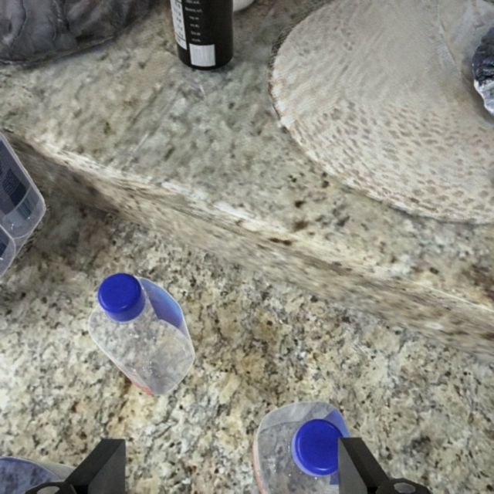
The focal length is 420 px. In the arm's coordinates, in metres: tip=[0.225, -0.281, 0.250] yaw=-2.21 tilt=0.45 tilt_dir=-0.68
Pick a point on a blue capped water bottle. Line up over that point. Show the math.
Blue capped water bottle: at (171, 355)
Spot straight below the gripper: (235, 476)
Error right in the picture ≈ -0.054 m
Error up in the picture ≈ 0.084 m
Picture right, in the arm's axes = (cos(yaw), sin(yaw)) = (cos(-2.21), sin(-2.21)) = (-0.597, -0.803)
Picture up, in the arm's axes = (-sin(yaw), cos(yaw)) = (0.803, -0.597)
Move = error right * picture right + error up * picture up = -0.054 * (-0.597, -0.803) + 0.084 * (0.803, -0.597) = (0.100, -0.007) m
Goal = tip + move = (0.225, -0.281) + (0.100, -0.007) = (0.325, -0.288) m
Distance to move = sqrt(0.100^2 + (-0.007)^2) = 0.100 m
Lined up before moving (within 0.02 m)? 0.100 >= 0.02, so no
